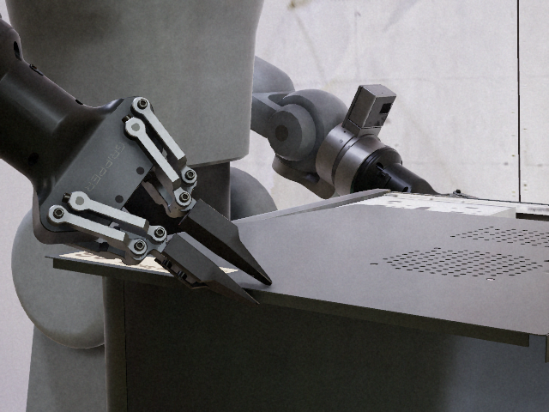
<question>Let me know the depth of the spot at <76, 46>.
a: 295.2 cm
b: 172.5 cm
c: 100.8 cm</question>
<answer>c: 100.8 cm</answer>
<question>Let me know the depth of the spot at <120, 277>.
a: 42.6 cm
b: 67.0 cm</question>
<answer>b: 67.0 cm</answer>
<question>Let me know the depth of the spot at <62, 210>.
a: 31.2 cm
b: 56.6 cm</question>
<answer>b: 56.6 cm</answer>
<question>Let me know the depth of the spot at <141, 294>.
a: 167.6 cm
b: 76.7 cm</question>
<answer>b: 76.7 cm</answer>
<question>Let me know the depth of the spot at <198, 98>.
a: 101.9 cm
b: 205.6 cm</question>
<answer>a: 101.9 cm</answer>
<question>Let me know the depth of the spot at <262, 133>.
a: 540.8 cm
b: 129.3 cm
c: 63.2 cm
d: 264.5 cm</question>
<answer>b: 129.3 cm</answer>
